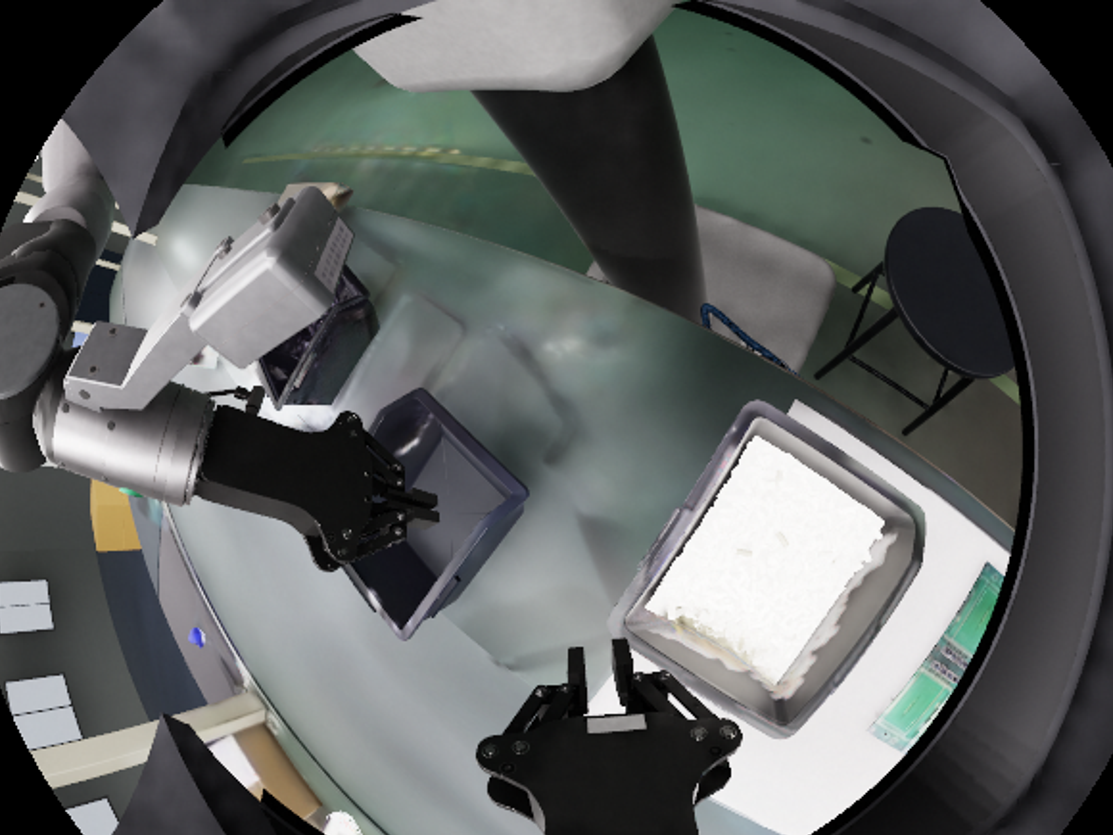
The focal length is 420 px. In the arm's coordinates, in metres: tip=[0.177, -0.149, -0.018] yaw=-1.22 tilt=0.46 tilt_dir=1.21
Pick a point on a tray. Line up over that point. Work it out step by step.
Tray: pixel (709, 674)
Spot straight below the gripper: (616, 628)
Error right in the picture ≈ 0.051 m
Error up in the picture ≈ -0.033 m
Picture right, in the arm's axes = (cos(yaw), sin(yaw)) = (cos(-1.22), sin(-1.22)) = (0.344, -0.939)
Picture up, in the arm's axes = (-sin(yaw), cos(yaw)) = (0.939, 0.344)
Move = error right × picture right + error up × picture up = 0.051 × (0.344, -0.939) + (-0.033) × (0.939, 0.344) = (-0.013, -0.059) m
New position = tip + move = (0.177, -0.149) + (-0.013, -0.059) = (0.164, -0.208) m
Distance to move = √((-0.013)² + (-0.059)²) = 0.060 m
Lined up before moving (within 0.02 m)? 0.060 ≥ 0.02, so no
